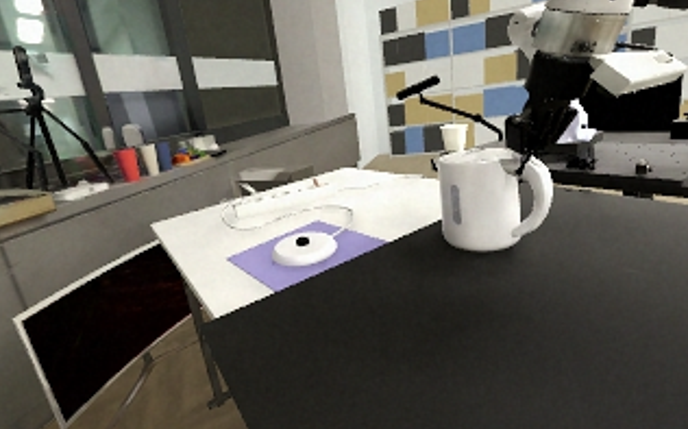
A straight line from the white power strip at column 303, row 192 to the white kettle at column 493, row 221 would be 59 cm long.
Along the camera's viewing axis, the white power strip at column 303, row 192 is 104 cm out.
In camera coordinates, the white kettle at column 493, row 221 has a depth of 59 cm.
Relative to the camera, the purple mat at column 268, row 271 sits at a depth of 66 cm.
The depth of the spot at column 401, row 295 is 52 cm.
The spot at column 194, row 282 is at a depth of 65 cm.
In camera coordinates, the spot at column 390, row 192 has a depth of 106 cm.
